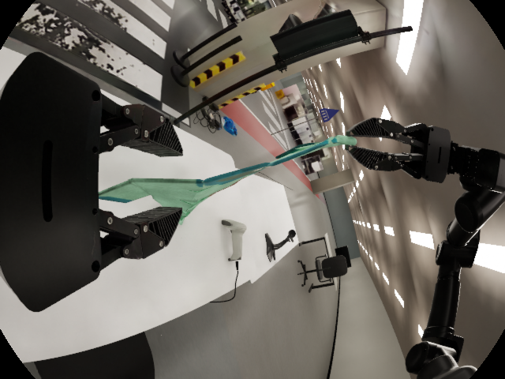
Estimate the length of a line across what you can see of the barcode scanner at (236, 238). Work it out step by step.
Real span ~ 14.7 cm
Edges: (233, 220), (240, 259)
Span in the image = sqrt((240 - 233)**2 + (259 - 220)**2) = 40 px
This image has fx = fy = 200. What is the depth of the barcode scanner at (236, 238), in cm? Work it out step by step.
Depth = focal length * real span / span in the image = 200 * 14.7 / 40 = 73.5 cm
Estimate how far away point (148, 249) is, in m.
0.121
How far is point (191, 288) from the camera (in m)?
0.495
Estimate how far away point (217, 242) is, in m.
0.678
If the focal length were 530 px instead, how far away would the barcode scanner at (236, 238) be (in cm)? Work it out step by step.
Depth = focal length * real span / span in the image = 530 * 14.7 / 40 = 194.8 cm
